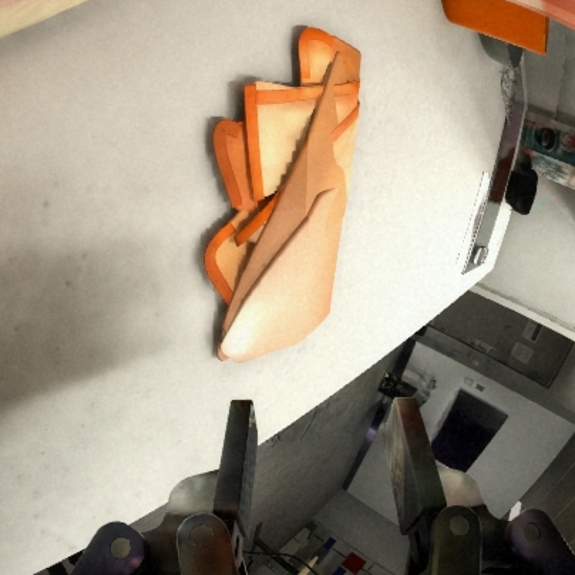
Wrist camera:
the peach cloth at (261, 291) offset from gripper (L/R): 2.3 cm to the left
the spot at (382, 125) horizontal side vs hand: right
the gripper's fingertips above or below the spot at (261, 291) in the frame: below
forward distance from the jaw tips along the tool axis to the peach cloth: 5.1 cm
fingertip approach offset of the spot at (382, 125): 13.7 cm
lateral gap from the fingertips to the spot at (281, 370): 1.9 cm to the left
